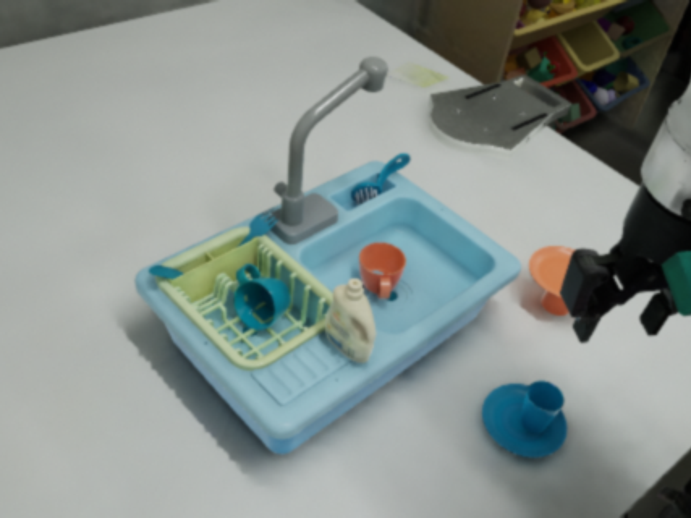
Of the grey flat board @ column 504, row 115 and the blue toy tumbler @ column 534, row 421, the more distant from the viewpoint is the grey flat board.
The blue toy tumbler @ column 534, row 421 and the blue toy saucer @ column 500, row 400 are 5.7 cm apart.
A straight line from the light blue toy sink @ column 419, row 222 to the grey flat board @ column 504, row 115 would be 40.2 cm long.
